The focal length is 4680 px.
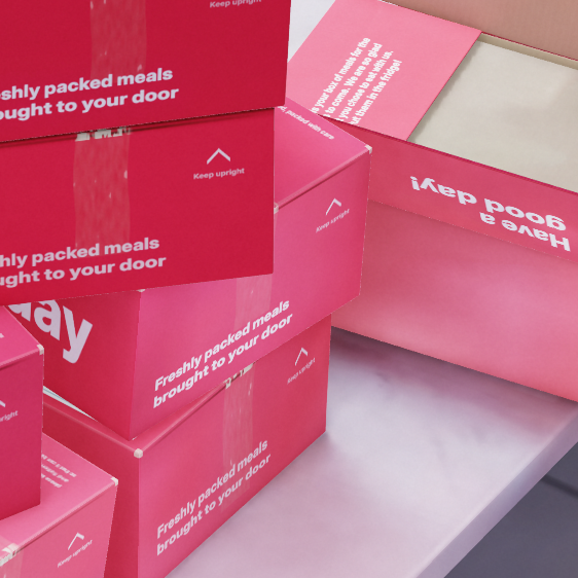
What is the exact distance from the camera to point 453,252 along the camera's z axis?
4.609 meters

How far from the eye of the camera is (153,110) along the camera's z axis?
159.43 inches

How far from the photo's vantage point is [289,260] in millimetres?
4349

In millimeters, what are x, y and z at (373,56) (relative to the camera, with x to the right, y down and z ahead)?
(87, -238, 4791)

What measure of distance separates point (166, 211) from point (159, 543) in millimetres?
407

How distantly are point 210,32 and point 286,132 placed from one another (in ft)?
1.211

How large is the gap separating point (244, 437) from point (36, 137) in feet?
1.731

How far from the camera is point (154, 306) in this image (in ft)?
13.822

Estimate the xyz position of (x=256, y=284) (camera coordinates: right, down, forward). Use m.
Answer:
(-0.030, -0.004, 4.326)

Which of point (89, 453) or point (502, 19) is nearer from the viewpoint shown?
point (89, 453)

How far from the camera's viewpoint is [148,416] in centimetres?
429.8

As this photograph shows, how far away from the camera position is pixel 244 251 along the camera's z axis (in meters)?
4.177

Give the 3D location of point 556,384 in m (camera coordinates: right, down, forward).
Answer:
(0.266, 0.094, 4.653)

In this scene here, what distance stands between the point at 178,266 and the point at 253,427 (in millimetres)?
336

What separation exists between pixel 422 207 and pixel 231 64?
22.72 inches

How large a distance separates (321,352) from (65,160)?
54.0 cm

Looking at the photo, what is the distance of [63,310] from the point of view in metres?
4.276

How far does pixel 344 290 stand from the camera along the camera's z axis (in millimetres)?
4452

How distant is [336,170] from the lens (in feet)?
14.210
